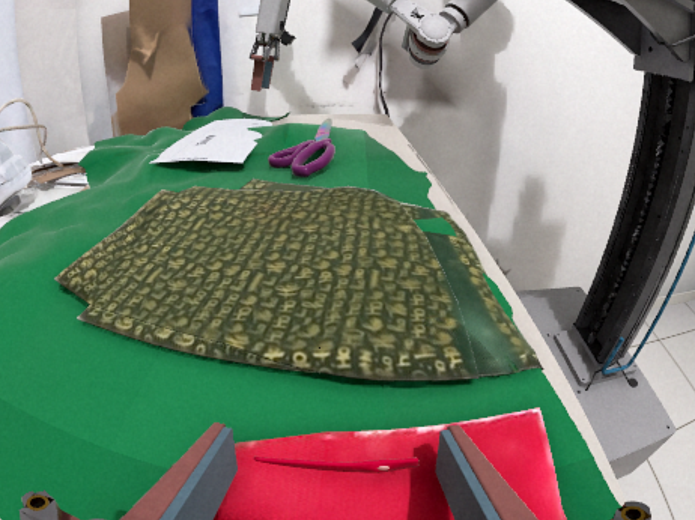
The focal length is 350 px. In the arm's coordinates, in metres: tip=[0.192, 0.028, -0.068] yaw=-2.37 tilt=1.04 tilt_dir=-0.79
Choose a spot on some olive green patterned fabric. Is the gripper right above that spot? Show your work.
Olive green patterned fabric: pixel (414, 305)
Going straight down, the gripper lands at: (336, 452)
Gap right in the picture ≈ 0.044 m
Gap up in the picture ≈ 0.093 m
Picture right, in the arm's axes = (cos(yaw), sin(yaw)) = (cos(-2.37), sin(-2.37)) = (-0.717, -0.697)
Picture up, in the arm's axes = (-sin(yaw), cos(yaw)) = (0.697, -0.717)
Move = gap right × picture right + gap up × picture up = 0.044 × (-0.717, -0.697) + 0.093 × (0.697, -0.717) = (0.033, -0.097) m
New position = tip + move = (0.192, 0.028) + (0.033, -0.097) = (0.225, -0.069) m
Distance to move = √(0.033² + (-0.097)²) = 0.102 m
Lined up (within 0.02 m)? 0.102 ≥ 0.02, so no
